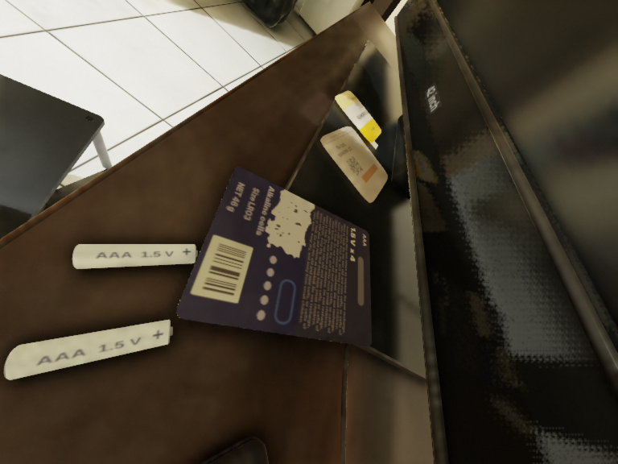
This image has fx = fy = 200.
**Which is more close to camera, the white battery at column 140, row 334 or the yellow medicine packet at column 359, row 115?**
the white battery

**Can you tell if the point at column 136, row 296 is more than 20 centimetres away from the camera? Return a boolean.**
false

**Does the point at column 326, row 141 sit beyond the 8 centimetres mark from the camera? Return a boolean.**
true

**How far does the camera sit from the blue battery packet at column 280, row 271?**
~11.3 centimetres

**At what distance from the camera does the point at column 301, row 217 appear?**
~13.5 centimetres

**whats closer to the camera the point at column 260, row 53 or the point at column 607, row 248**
the point at column 607, row 248

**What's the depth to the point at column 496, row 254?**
~12.4 centimetres

